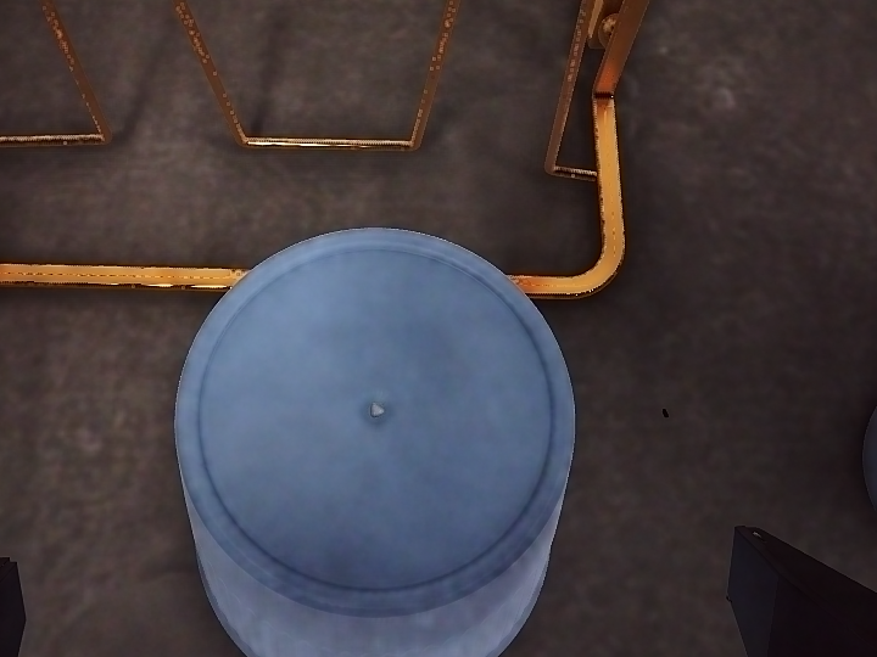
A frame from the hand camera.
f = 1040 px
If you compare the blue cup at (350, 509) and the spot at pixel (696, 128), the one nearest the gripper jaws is the blue cup at (350, 509).
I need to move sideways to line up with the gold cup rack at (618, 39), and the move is 62 mm right.
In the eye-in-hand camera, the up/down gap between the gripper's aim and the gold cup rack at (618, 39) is 50 mm up.
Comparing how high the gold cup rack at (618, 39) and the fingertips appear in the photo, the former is higher.
